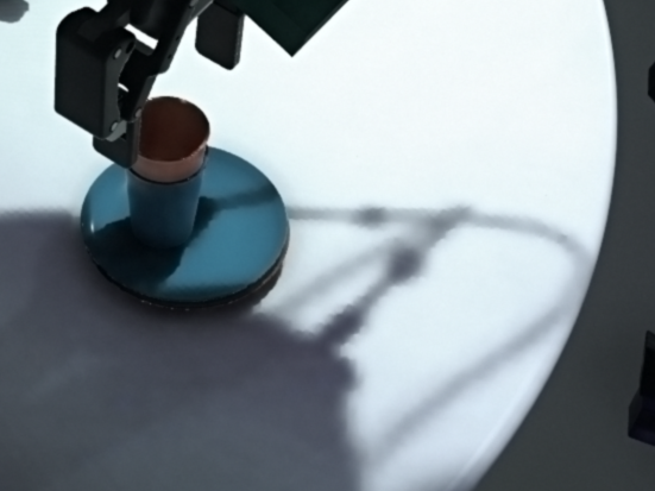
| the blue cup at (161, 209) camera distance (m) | 1.44 |
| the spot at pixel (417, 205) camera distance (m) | 1.51 |
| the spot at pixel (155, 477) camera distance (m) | 1.40 |
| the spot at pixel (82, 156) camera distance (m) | 1.52 |
